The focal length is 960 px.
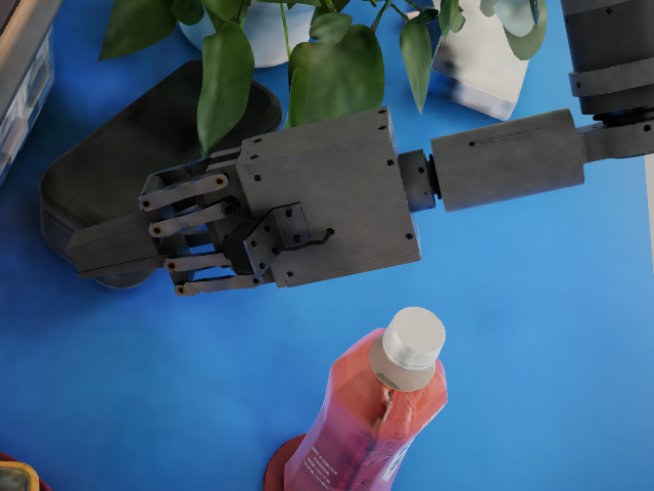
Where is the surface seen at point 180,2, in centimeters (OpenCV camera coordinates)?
(-10.8, -17.8, 70.3)

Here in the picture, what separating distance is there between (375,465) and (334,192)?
16.5 cm

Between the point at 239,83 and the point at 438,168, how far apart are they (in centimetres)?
22.0

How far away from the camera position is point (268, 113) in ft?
2.56

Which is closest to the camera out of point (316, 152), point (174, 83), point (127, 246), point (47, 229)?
point (316, 152)

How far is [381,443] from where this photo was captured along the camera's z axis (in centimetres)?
53.8

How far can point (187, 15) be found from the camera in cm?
71.3

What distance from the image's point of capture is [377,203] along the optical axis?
22.61 inches

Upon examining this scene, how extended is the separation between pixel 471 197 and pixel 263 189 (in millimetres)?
124

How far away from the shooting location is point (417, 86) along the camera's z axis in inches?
31.31

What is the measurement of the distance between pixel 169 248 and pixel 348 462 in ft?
0.58

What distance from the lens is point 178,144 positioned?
74.0 centimetres

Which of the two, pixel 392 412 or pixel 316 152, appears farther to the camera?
pixel 316 152

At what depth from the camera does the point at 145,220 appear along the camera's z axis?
1.980ft

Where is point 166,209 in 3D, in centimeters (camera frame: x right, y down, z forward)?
(-10.1, -2.3, 60.3)

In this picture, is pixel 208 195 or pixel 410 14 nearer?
pixel 208 195

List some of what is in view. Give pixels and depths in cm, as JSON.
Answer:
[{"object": "green potted plant", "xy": [352, 88], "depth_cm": 72.5}]

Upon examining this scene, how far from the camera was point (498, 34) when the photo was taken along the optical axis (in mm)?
973
